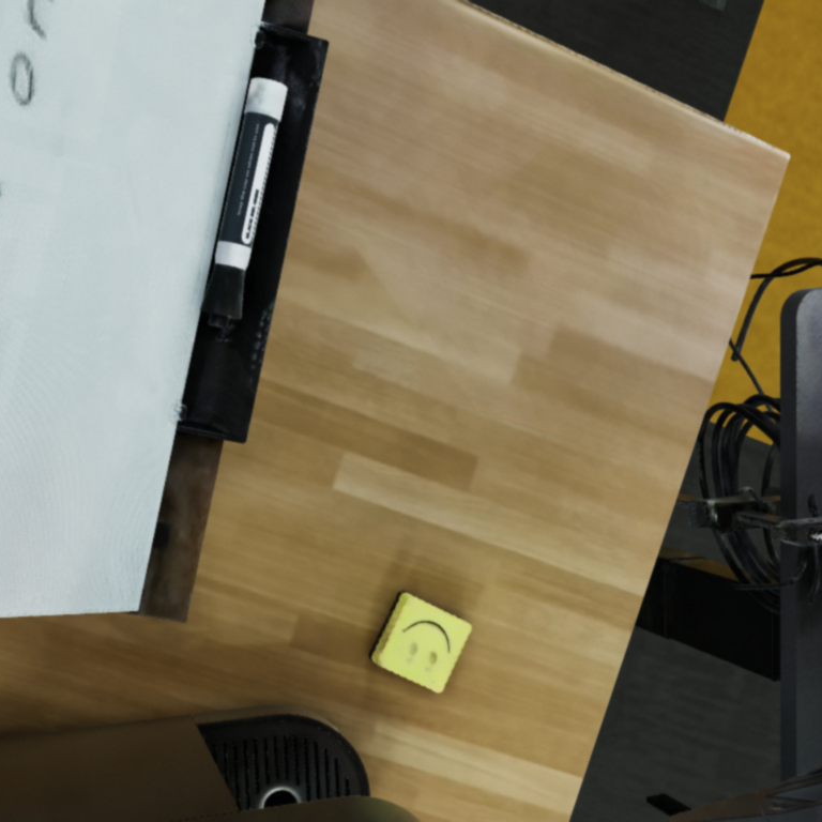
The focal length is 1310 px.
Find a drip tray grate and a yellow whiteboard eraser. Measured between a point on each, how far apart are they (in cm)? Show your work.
Drip tray grate: pixel (214, 737), depth ≈ 82.4 cm
Yellow whiteboard eraser: pixel (429, 628), depth ≈ 86.9 cm
Difference in the image plane ≈ 15.0 cm
Depth difference = 86.9 - 82.4 = 4.5 cm
Total distance = sqrt(difference in the image plane^2 + depth difference^2) = sqrt(15.0^2 + 4.5^2) = 15.7 cm
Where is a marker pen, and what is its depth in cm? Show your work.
Position in the image: (236, 225)
Opposite edges: (232, 266), (270, 79)
Size in the image = sqrt((270 - 232)^2 + (266 - 79)^2) = 191 px
Physical size ≈ 9.2 cm
Distance = focal length * physical size / size in the image = 1310 * 9.2 / 191 = 63.1 cm
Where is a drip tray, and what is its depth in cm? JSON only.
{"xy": [273, 711], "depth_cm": 84.2}
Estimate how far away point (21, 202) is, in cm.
51.5
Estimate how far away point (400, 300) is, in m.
0.879
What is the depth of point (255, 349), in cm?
64.4
